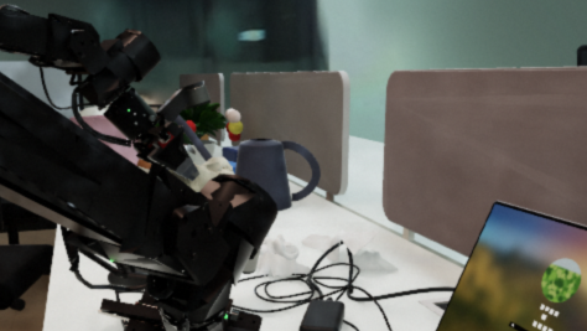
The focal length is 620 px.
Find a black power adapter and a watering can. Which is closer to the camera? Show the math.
Black power adapter: pixel (316, 320), depth ≈ 82.0 cm
Watering can: pixel (264, 153), depth ≈ 156.8 cm
Comparison: 82.0 < 156.8
Closer: black power adapter
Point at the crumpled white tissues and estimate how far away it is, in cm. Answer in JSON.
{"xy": [374, 260], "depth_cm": 111.1}
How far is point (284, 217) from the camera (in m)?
1.527
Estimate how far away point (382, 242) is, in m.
1.297
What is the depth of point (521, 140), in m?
0.944
